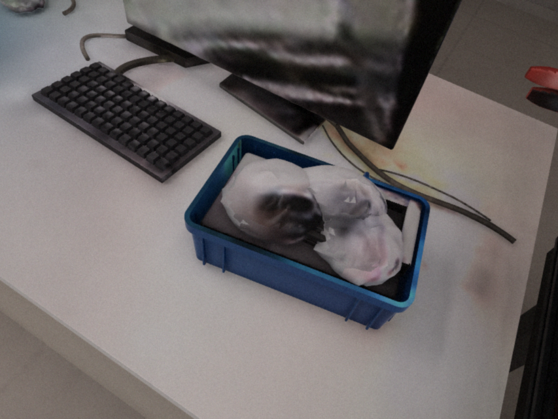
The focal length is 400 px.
point-to-point distance the keyboard @ x=116, y=110–the cables @ x=367, y=162 - 41.5 cm
which farther the cables @ x=367, y=162 vs the spot at pixel x=442, y=35 - The cables @ x=367, y=162
the keyboard @ x=116, y=110 camera depth - 65.0 cm
camera-nearest of the spot at pixel x=319, y=188 and the spot at pixel x=162, y=146 - The spot at pixel x=319, y=188
